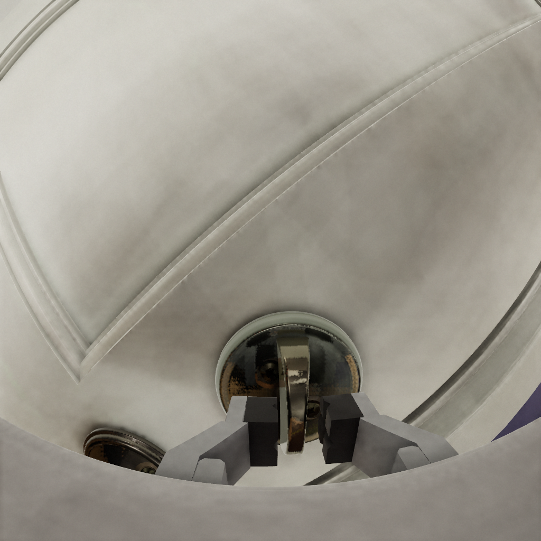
The point at (225, 227) appears at a camera distance of 10.9cm.
A straight line from the point at (202, 154) to the point at (225, 227) would be 4.2cm long.
From the viewpoint of this photo, the point at (202, 154) is 11.9cm away.
The photo places the point at (384, 216) at a depth of 10.4cm.
The depth at the point at (315, 264) is 10.6cm.
From the viewpoint of this photo, the point at (397, 306) is 10.7cm away.
Straight-line distance, the point at (384, 216) to the point at (85, 49): 22.2cm.
